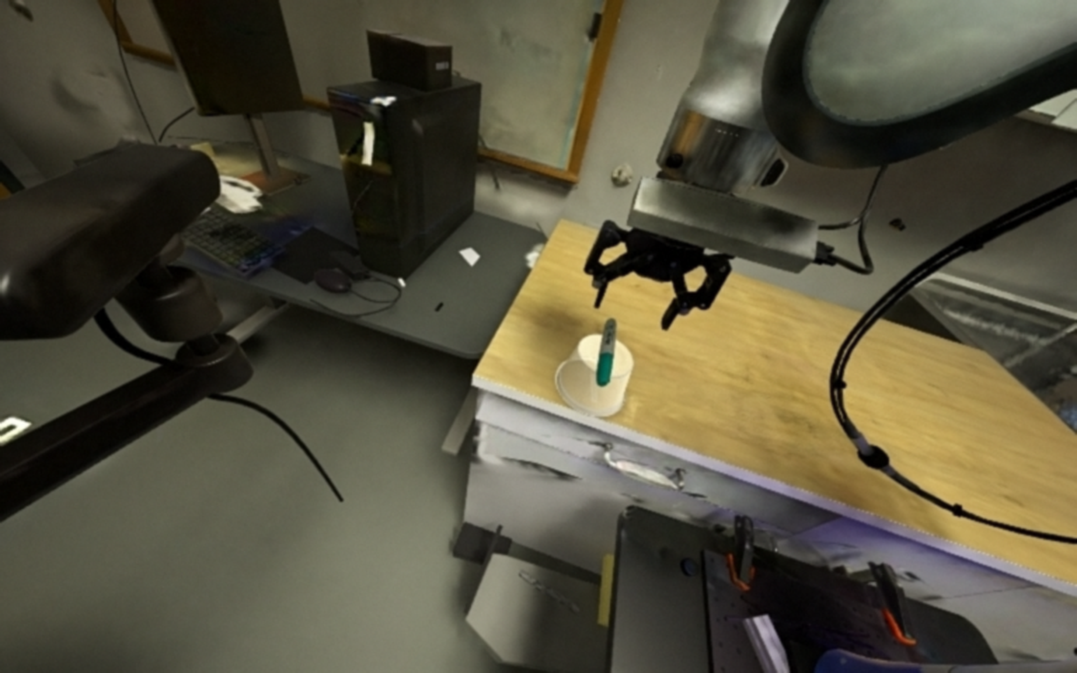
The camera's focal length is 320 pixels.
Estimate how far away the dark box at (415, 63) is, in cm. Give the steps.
Physical span ≈ 15.2 cm
Edge pixels: (388, 62), (451, 65)
Span in the image = √((451 - 388)² + (65 - 62)²) = 63 px
Depth = focal length × physical span / span in the image = 320 × 15.2 / 63 = 77.2 cm
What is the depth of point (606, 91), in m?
1.016
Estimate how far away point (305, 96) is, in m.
1.211
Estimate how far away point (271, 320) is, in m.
1.599
